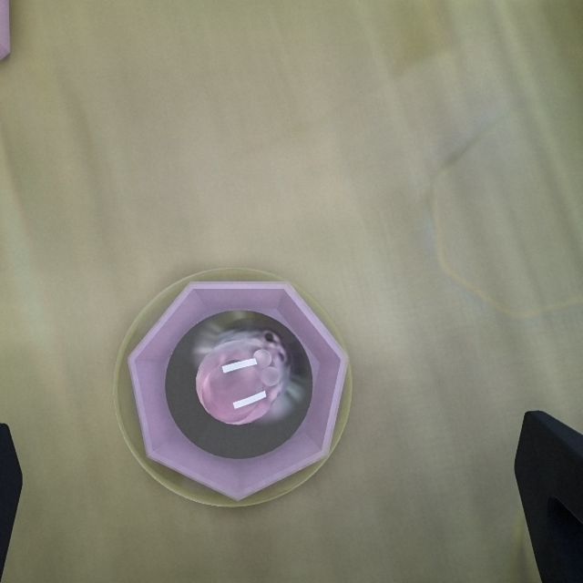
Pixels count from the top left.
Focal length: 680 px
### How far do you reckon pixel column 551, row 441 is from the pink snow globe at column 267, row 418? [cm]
Straight line: 4.5 centimetres.

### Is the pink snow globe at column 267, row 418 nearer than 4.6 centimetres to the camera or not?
no

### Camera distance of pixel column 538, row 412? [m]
Close to 0.116 metres.

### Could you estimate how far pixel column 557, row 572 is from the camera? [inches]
Estimated at 4.2 inches.

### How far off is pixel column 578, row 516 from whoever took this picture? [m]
I'd estimate 0.099 metres.

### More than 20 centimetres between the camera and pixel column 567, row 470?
no

